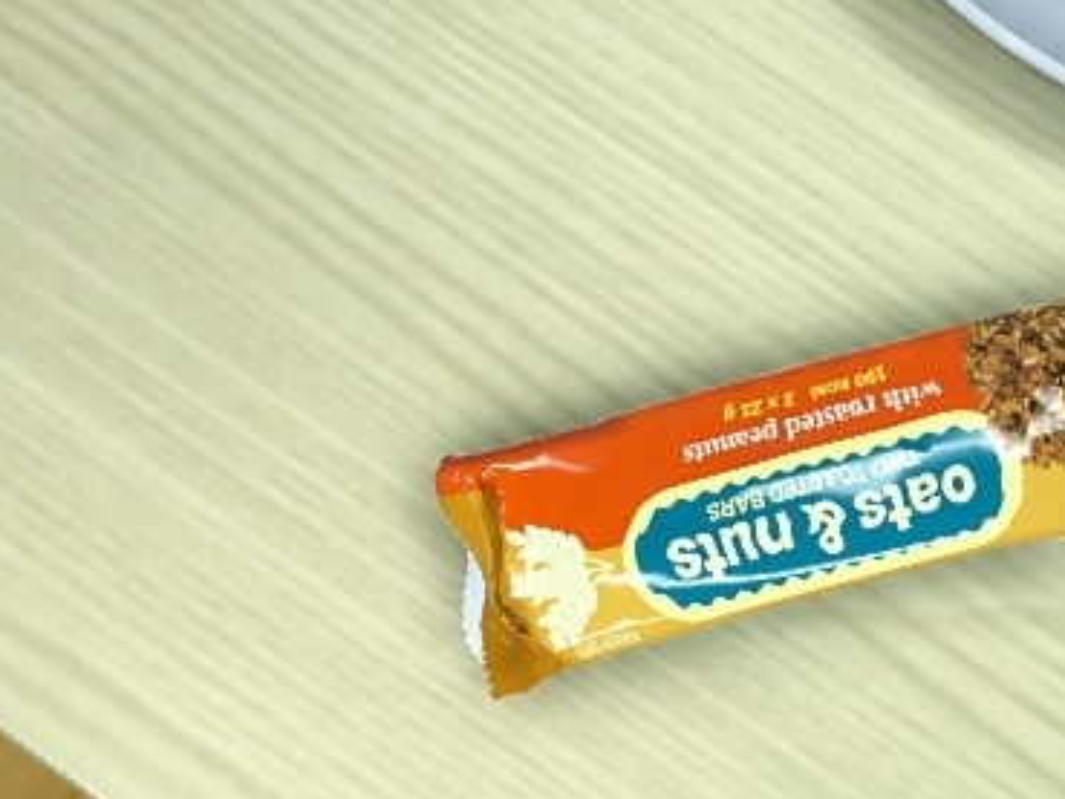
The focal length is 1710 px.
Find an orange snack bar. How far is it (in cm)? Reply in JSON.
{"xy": [786, 477], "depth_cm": 27.8}
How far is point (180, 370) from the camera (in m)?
0.31
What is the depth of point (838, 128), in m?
0.31
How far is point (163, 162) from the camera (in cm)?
31.0
